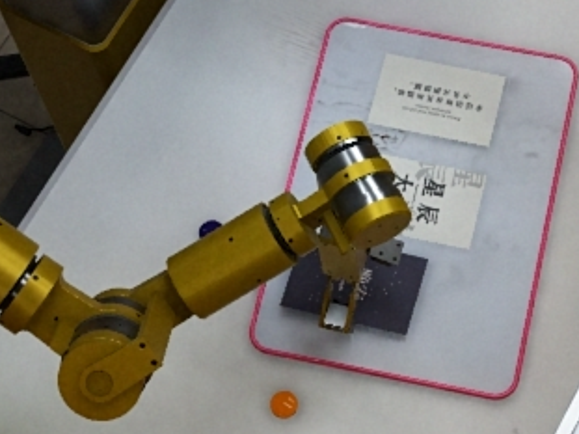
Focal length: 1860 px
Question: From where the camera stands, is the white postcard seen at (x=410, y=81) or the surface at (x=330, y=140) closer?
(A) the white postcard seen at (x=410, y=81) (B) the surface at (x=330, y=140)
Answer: (B)

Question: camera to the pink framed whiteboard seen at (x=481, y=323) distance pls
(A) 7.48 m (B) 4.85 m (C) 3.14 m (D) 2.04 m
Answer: (D)

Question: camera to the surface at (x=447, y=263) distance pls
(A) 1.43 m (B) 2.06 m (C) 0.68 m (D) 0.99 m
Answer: (B)

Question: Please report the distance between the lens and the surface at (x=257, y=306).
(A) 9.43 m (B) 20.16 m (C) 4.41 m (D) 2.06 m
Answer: (D)

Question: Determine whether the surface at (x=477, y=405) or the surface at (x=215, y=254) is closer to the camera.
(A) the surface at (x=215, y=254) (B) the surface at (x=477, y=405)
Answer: (A)

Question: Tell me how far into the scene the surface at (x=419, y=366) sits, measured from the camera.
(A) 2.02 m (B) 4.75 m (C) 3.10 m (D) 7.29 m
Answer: (A)

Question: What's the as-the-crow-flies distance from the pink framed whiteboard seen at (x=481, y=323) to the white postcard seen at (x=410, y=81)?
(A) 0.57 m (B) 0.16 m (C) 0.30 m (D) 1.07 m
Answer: (C)

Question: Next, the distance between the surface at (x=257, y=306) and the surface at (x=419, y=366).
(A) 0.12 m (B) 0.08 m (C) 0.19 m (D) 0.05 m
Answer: (C)

